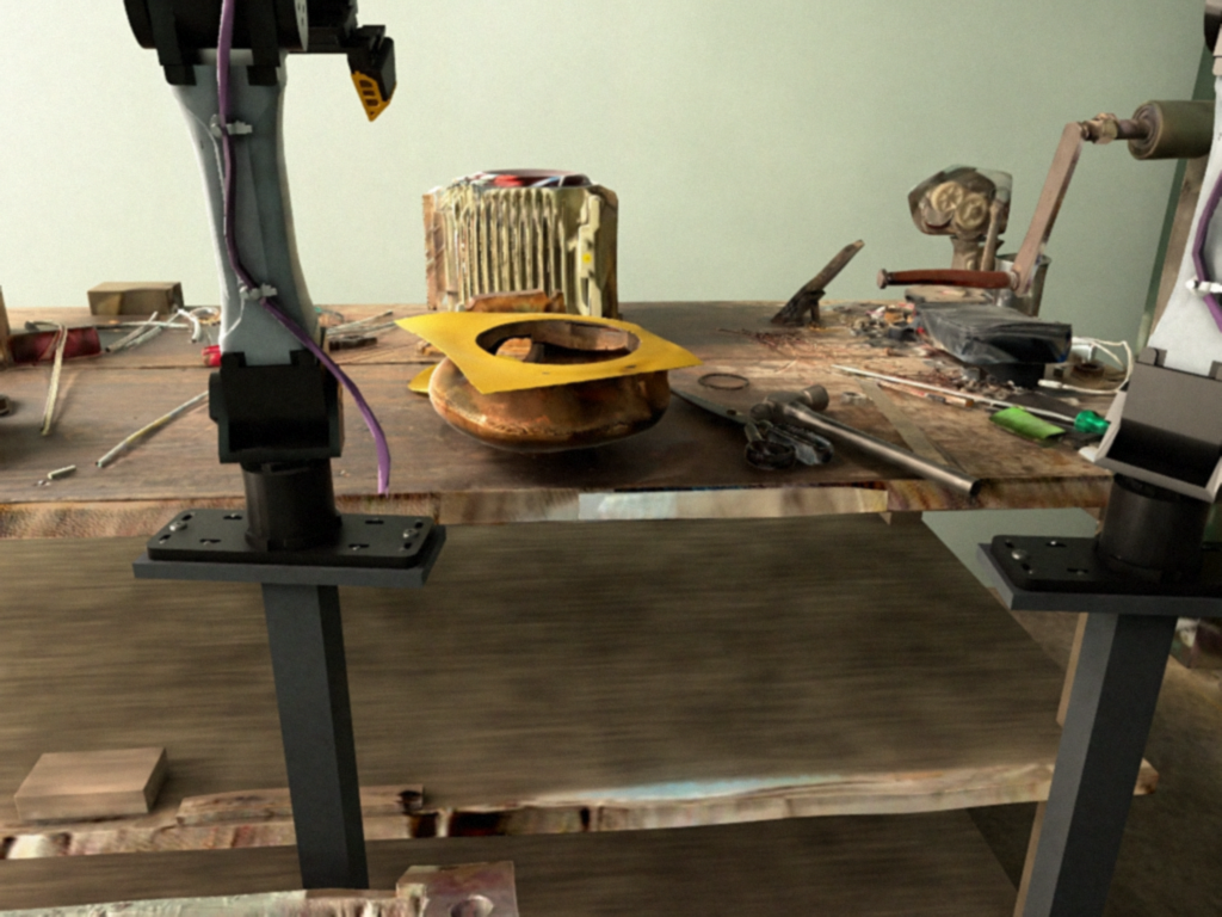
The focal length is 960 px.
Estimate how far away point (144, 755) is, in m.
1.042
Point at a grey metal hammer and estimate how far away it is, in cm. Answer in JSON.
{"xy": [797, 406], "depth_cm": 101.3}
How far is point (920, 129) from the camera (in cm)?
223.2
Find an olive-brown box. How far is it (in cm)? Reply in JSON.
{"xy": [147, 297], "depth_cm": 145.5}
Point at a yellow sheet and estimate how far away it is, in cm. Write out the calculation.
Location: (439, 328)
Edge pixels: (443, 352), (690, 352)
Apparent span = 690 − 443 = 247 px
Real span ≈ 22.6 cm
Distance from the camera = focal length × real span / apparent span = 960 × 22.6 / 247 = 87.8 cm
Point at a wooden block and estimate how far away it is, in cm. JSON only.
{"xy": [92, 791], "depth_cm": 98.9}
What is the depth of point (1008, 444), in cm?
98.5
